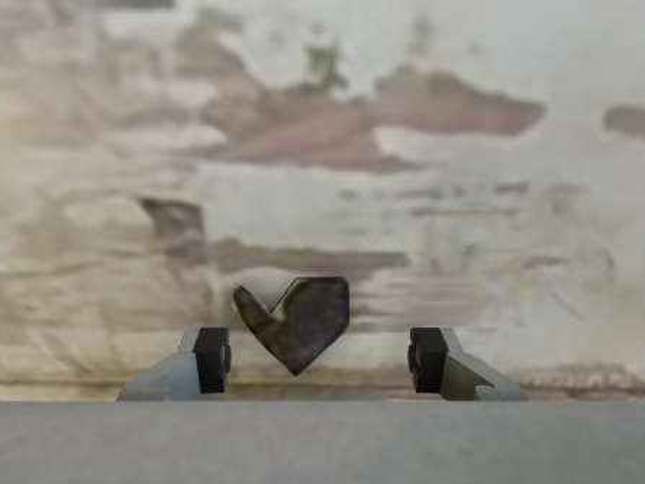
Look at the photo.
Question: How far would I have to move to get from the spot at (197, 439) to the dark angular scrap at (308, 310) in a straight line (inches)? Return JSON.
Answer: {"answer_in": 4}

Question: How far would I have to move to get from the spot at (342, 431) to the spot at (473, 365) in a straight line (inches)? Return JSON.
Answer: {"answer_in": 2}

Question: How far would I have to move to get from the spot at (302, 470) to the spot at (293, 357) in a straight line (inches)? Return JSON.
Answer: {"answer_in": 4}

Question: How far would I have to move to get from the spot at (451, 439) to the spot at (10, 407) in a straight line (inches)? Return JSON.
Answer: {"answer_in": 4}

